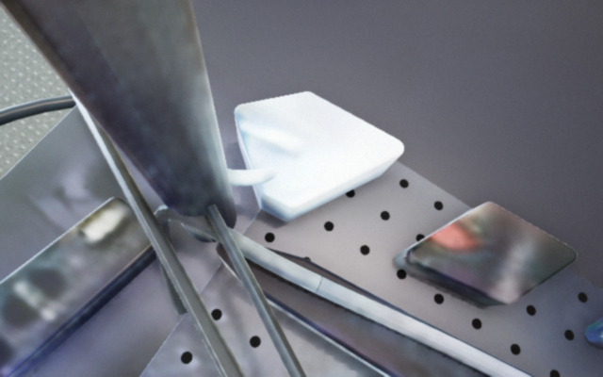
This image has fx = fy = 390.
Say the depth of the small white box at [315, 159].
Answer:
200 mm.
Say the depth of the dark glossy slab at [497, 244].
Answer:
215 mm.
Say the depth of the surface at [7, 130].
Answer:
1012 mm.
Say the depth of the surface at [440, 131].
Answer:
272 mm.
Say the depth of the surface at [470, 349].
Answer:
170 mm.
Say the depth of the surface at [218, 155].
Answer:
135 mm.
Please compare the surface at [350, 55] and the surface at [393, 267] and say which is nearer to the camera.
Answer:
The surface at [393, 267].
How far into the scene is the surface at [110, 105], counting from the camera?
Answer:
81 mm.
